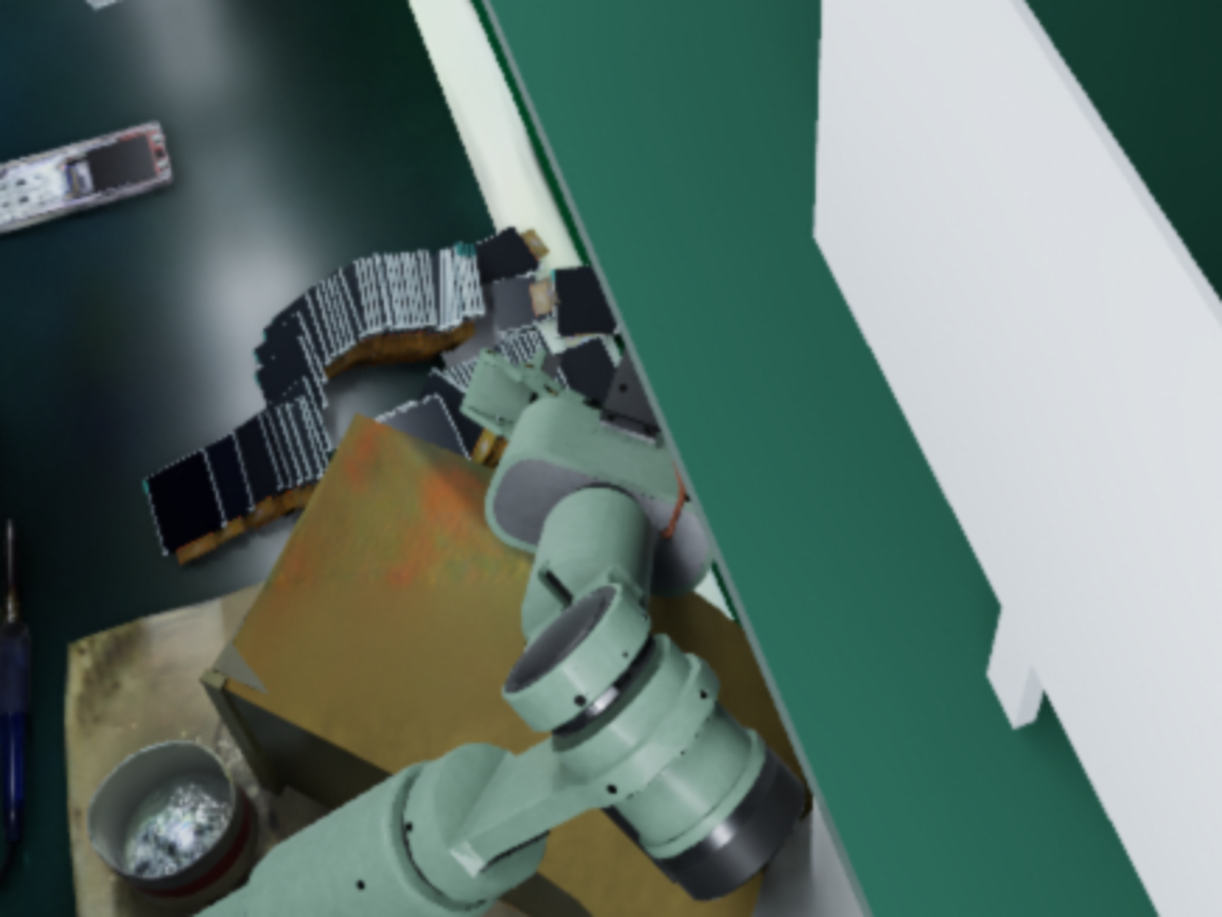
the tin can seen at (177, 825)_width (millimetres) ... 93
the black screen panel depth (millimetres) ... 1219
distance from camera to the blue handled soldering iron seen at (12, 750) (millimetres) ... 1108
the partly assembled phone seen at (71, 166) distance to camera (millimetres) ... 1380
